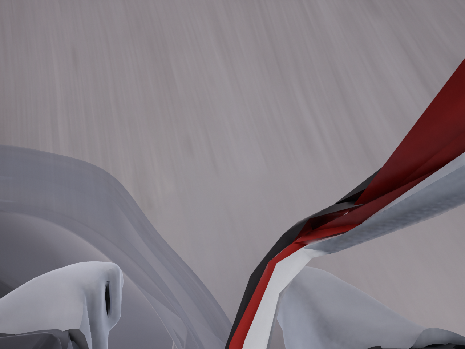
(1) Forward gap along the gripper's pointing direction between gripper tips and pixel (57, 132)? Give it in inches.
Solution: 12.0 inches
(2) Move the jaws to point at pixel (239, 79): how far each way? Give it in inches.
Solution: right: 0.3 inches, then up: 1.6 inches
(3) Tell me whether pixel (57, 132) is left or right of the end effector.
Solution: left
